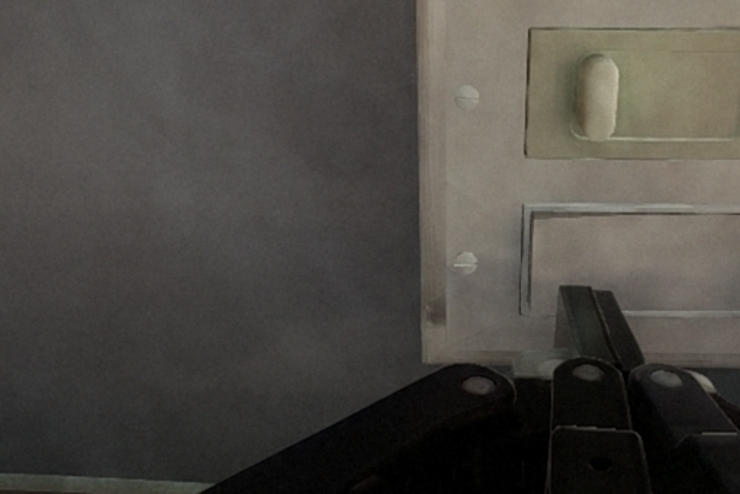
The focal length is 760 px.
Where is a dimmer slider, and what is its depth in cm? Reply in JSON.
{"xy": [591, 69], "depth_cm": 18.3}
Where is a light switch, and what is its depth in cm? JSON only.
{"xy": [647, 276], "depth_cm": 20.8}
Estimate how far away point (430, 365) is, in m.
0.227
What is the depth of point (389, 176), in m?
0.207
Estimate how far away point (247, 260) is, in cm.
21.6
